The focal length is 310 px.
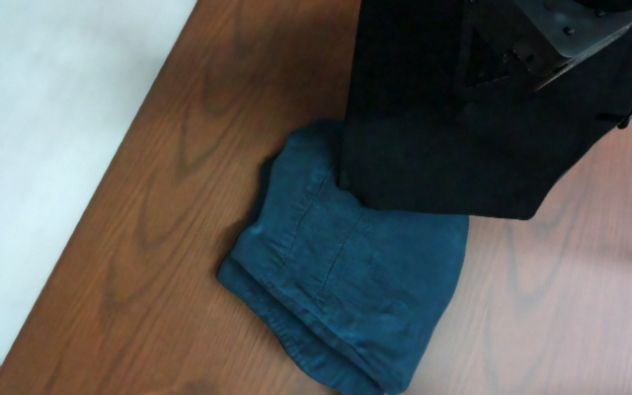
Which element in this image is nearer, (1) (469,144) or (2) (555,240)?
(1) (469,144)

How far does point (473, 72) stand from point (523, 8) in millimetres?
102

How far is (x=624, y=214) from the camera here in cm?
39.8

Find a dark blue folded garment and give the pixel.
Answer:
(353,276)

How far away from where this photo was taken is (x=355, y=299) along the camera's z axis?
1.103 feet

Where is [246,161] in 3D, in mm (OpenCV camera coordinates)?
(-96, -50, 431)

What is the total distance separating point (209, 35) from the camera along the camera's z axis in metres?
0.483

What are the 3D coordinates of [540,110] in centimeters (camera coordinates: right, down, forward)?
(15.5, -6.0, 21.5)

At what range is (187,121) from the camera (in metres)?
0.448

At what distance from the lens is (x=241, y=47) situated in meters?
0.476

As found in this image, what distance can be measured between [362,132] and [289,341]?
0.222 meters

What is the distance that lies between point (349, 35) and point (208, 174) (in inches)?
11.66

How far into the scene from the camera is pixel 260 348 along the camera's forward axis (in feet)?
1.223

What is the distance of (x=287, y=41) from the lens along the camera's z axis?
47.6 centimetres

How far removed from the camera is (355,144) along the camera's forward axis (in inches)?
12.23

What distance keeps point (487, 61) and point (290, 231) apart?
0.241m

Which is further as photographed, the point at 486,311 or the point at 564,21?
the point at 486,311

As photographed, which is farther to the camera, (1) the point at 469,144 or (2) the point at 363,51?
(2) the point at 363,51
